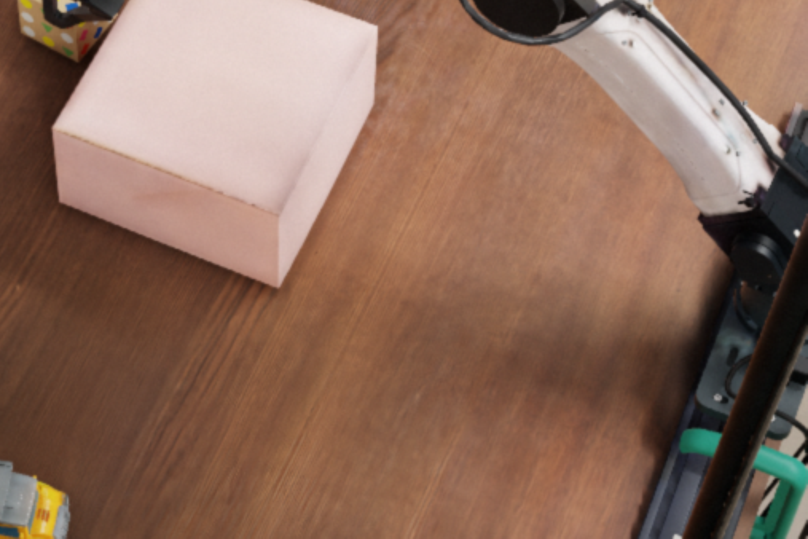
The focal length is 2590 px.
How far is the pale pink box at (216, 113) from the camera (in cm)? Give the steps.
Real span ≈ 20.6 cm
Opposite edges: (91, 63), (343, 164)
Span in pixels = √((343 − 91)² + (164 − 63)²) = 271 px
Depth = focal length × real span ÷ span in pixels = 2590 × 20.6 ÷ 271 = 196.9 cm
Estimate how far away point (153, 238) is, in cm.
193.2
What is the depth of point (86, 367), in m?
1.870
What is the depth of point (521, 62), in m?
2.036
